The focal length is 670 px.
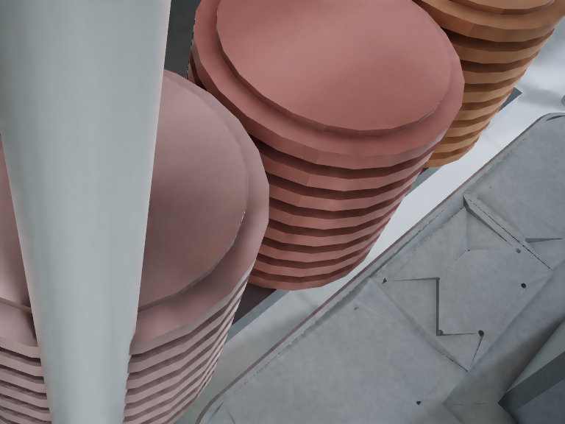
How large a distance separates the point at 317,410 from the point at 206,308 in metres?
0.16

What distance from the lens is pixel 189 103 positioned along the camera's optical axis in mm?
335

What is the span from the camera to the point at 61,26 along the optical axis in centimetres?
11.9

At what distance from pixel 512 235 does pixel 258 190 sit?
280mm

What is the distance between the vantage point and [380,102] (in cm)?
36.7

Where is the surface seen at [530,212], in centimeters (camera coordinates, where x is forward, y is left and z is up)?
(54.2, -20.2, 0.0)

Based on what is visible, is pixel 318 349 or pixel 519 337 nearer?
pixel 318 349

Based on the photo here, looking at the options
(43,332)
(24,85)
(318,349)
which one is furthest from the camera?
(318,349)

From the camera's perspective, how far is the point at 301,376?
0.42 meters

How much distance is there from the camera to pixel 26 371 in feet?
0.91

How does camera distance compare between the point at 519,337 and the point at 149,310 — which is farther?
the point at 519,337

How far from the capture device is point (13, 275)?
0.860 feet

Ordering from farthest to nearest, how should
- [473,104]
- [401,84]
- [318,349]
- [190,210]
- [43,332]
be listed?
[473,104] → [318,349] → [401,84] → [190,210] → [43,332]

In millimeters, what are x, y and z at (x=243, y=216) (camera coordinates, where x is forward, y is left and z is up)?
(303, 18, -2)

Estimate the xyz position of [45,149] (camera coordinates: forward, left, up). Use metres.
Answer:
(0.148, 0.053, 0.014)

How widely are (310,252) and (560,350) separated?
0.16 metres

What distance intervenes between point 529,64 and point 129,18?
44.6 cm

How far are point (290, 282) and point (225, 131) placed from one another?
0.16 metres

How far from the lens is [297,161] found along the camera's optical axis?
1.194 ft

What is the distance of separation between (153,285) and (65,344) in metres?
0.05

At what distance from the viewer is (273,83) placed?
1.169 feet

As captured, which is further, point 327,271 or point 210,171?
point 327,271

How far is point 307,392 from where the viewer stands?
412mm
